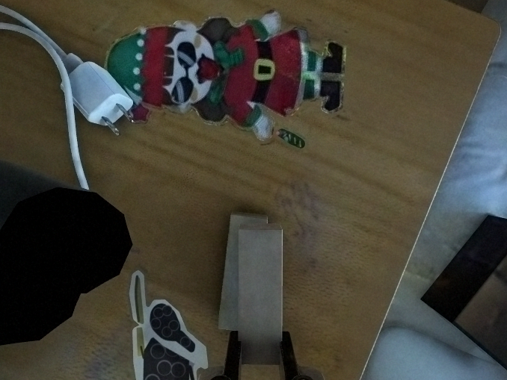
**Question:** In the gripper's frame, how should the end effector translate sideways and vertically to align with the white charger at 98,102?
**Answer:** 3.8 inches to the left, then 5.7 inches up

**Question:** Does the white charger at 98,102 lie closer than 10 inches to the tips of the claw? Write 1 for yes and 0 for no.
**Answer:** 1

